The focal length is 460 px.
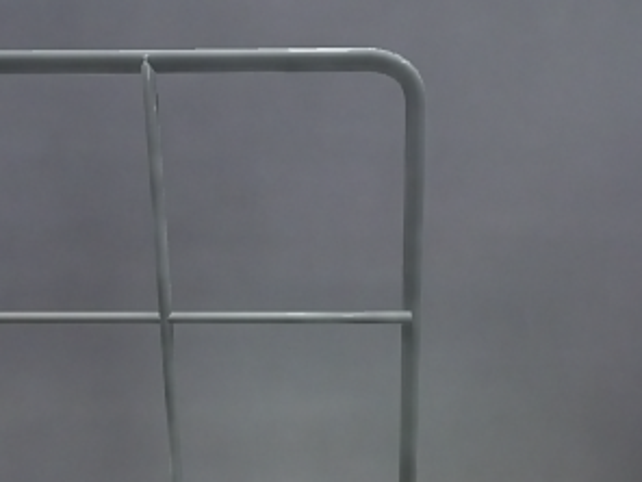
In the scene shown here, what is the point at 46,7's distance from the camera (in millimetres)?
346

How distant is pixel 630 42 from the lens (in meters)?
0.30

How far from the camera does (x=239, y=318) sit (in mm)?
92

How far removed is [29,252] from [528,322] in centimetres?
38.4

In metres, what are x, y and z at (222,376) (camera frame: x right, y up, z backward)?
(-0.073, -0.106, -0.377)

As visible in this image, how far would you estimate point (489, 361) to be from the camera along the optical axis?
352mm

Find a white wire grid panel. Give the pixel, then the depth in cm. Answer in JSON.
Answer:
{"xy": [174, 61], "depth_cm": 8.5}

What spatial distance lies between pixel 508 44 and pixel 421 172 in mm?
286

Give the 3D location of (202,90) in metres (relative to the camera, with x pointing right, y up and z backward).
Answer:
(-0.081, 0.109, -0.343)

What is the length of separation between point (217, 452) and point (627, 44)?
1.435 feet

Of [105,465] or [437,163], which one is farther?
[105,465]

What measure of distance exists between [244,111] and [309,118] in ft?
0.15

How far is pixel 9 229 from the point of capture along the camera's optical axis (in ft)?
1.23

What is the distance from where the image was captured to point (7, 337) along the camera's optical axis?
1.278ft

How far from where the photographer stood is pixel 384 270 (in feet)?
1.15

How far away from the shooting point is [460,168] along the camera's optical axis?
331 millimetres

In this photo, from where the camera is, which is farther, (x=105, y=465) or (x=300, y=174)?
(x=105, y=465)
